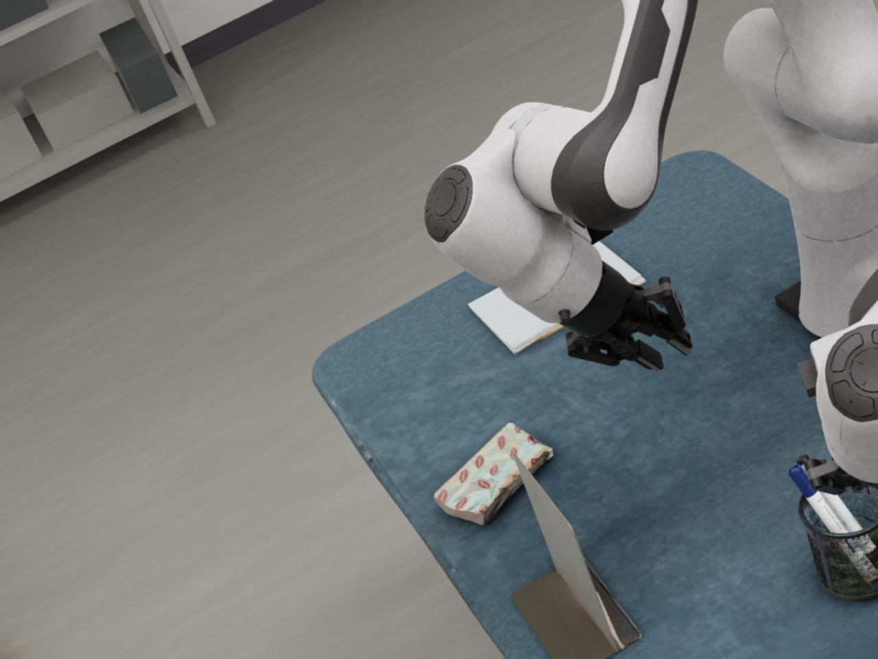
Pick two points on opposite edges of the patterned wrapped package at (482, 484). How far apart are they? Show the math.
Actual span ≈ 14.2 cm
Edges: (452, 515), (532, 436)
Span in the image = √((532 - 452)² + (515 - 436)²) = 112 px
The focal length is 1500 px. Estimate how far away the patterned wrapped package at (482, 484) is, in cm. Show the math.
Depth = focal length × actual span / span in the image = 1500 × 14.2 / 112 = 190.2 cm
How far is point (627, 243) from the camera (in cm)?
213.7
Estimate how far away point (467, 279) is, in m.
2.189
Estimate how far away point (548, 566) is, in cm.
169.3
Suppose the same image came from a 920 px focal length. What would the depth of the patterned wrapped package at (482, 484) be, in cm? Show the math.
Depth = focal length × actual span / span in the image = 920 × 14.2 / 112 = 116.6 cm
